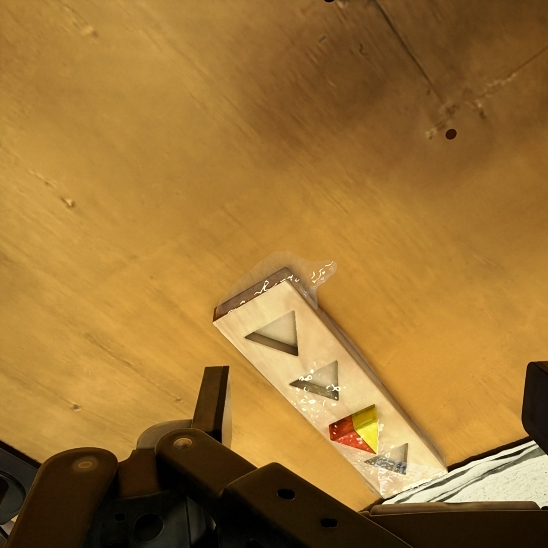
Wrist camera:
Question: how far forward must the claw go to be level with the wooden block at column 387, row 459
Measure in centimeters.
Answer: It's 16.7 centimeters.

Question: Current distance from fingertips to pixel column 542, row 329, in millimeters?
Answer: 222 millimeters, roughly.

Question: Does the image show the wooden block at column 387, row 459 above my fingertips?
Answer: No.

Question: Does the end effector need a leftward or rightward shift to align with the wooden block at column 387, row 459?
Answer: Right, as far as I can tell.

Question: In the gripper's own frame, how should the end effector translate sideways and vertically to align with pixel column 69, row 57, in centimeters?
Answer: It's 12.1 centimeters to the left and 10.6 centimeters up.

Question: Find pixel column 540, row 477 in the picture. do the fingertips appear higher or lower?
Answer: In the picture, the fingertips appear higher than pixel column 540, row 477.

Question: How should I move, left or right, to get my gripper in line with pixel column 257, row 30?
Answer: Left, I think.

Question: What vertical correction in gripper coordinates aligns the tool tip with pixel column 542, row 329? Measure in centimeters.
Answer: The gripper's vertical error to pixel column 542, row 329, expressed in its own frame, is 4.9 centimeters down.

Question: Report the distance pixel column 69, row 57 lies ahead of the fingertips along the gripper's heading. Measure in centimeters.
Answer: Still 11.3 centimeters.

